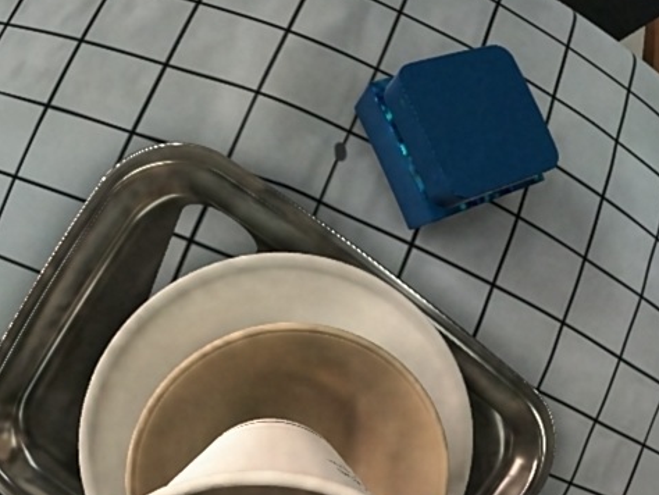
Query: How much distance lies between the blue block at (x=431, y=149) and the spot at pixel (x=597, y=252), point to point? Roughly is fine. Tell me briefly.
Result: 0.14 m
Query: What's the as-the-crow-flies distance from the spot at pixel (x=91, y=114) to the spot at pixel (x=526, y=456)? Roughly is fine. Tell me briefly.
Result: Best guess: 0.27 m.
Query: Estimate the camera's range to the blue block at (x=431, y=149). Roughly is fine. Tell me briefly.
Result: 0.20 m, roughly.
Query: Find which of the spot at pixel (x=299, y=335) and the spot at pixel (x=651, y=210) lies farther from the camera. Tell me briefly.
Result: The more distant is the spot at pixel (x=651, y=210).
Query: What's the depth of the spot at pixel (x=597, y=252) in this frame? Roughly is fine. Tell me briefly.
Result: 0.27 m from the camera.
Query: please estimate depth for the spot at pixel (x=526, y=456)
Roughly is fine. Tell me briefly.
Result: Maybe 0.24 m.
